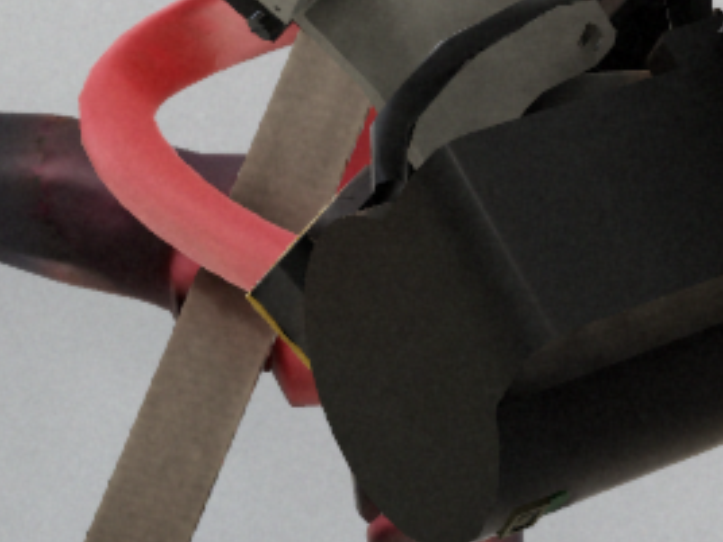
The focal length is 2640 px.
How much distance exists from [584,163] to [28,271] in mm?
364

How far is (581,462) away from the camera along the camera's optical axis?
0.41m

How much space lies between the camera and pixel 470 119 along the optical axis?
0.52 meters

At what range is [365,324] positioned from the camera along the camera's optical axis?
1.402ft

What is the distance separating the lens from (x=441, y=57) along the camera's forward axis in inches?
17.91

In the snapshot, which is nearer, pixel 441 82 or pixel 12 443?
pixel 441 82

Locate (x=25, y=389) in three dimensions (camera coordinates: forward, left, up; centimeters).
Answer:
(75.3, 9.6, -3.4)

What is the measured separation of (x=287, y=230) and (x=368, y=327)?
0.930 feet

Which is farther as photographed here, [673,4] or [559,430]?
[673,4]

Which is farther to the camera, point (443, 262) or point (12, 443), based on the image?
point (12, 443)

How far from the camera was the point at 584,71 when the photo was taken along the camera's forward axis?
0.53m

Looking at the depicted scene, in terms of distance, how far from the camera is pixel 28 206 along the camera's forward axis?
72.2 cm

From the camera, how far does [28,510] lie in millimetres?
737

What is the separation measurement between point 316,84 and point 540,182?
1.055 ft

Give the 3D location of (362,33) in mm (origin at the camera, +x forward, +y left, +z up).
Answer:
(508, 0, 46)

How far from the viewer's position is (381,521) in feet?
2.26

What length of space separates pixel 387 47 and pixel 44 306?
0.911 ft

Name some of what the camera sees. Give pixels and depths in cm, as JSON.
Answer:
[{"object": "hand file", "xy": [230, 330], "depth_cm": 70.5}]
